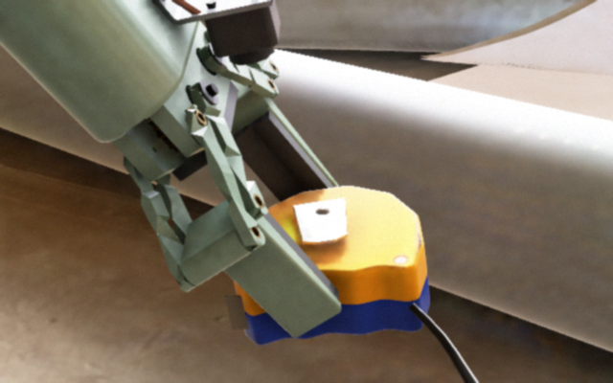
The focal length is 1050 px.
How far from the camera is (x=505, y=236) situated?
518 mm

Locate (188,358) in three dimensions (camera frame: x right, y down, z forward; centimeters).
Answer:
(-6.8, 9.6, 59.9)

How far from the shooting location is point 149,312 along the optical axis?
64.5 cm

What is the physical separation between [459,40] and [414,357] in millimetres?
370

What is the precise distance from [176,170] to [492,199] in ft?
0.647

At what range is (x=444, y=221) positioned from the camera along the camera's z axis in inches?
21.32

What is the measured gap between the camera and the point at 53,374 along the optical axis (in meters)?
0.606

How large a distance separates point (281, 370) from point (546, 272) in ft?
0.524

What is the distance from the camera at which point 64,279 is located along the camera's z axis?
69.3cm

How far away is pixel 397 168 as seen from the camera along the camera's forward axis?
0.562 meters

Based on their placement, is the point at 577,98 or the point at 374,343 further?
the point at 577,98

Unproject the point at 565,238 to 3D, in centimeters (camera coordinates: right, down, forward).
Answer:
(12.3, 2.2, 49.6)

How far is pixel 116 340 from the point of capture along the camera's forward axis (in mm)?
625

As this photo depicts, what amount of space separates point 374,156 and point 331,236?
16.5 centimetres

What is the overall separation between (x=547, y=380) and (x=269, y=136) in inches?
8.08

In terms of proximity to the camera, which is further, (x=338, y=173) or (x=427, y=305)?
(x=338, y=173)

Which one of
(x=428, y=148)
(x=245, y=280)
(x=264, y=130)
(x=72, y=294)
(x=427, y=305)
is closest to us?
(x=245, y=280)

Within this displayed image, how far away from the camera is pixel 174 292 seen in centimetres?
65.9

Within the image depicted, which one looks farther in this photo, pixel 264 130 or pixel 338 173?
pixel 338 173

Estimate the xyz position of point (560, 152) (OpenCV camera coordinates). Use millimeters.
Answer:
(125, -19, 514)

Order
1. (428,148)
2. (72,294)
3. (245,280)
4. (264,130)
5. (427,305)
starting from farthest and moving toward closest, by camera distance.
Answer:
(72,294), (428,148), (264,130), (427,305), (245,280)

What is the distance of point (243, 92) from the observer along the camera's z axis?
1.465 ft

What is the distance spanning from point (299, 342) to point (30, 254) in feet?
0.763
